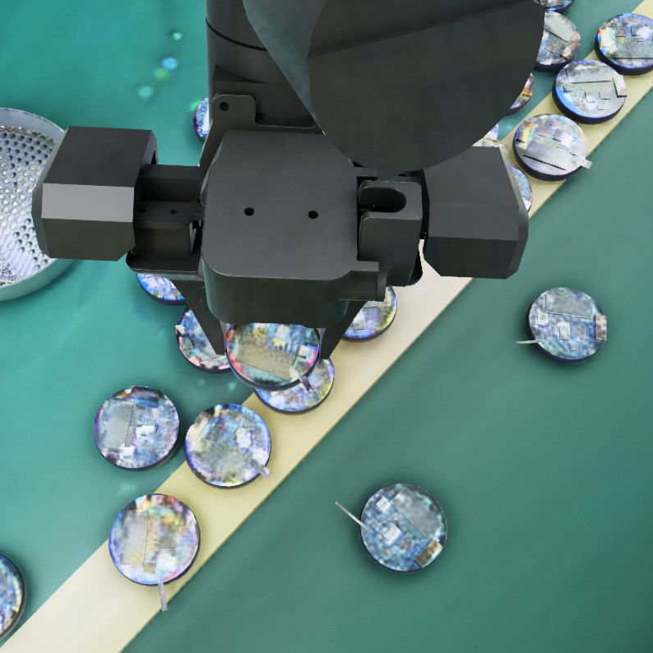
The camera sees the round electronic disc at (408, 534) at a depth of forty centimetres.
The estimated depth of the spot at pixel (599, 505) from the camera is forty-two centimetres.
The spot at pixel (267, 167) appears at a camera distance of twenty-five centimetres.
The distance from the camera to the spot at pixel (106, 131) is thirty-one centimetres.
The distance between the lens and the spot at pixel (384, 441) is forty-two centimetres.
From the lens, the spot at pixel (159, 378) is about forty-two centimetres away.
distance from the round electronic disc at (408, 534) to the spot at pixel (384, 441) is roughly five centimetres
